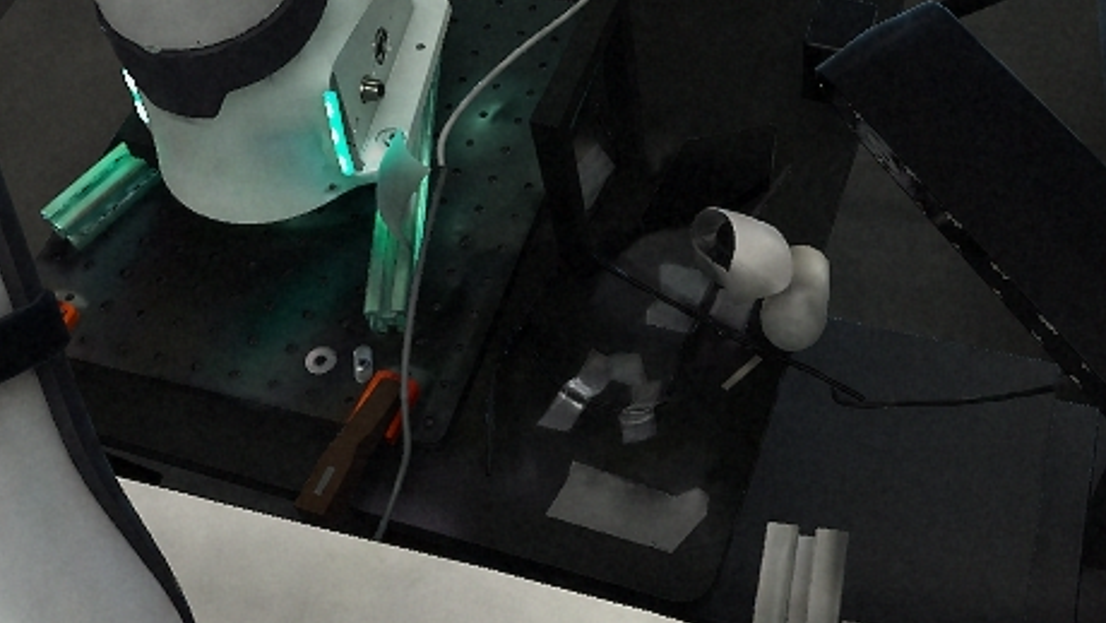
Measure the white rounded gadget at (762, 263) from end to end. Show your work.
True size ≈ 9.9 cm
Edges: (708, 209), (824, 325)
Size in the image = √((824 - 708)² + (325 - 209)²) = 164 px
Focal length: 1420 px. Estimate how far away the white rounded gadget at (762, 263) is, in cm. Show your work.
Depth = focal length × true size / size in the image = 1420 × 9.9 / 164 = 85.7 cm
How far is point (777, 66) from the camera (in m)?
0.999
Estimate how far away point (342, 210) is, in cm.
92.5
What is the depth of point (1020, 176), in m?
0.305
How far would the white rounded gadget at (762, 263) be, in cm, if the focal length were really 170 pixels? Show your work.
Depth = focal length × true size / size in the image = 170 × 9.9 / 164 = 10.3 cm
